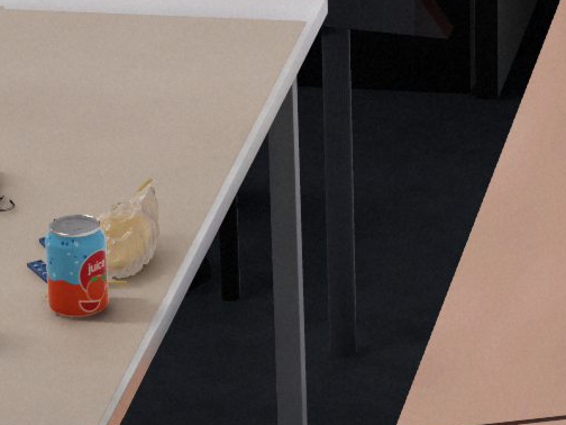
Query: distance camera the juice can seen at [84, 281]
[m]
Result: about 3.79 m
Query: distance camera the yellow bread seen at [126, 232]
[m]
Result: about 3.90 m
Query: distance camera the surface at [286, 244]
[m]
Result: about 4.85 m
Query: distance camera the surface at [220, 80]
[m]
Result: about 4.43 m
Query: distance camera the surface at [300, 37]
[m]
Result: about 4.56 m
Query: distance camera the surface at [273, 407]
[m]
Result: about 5.37 m
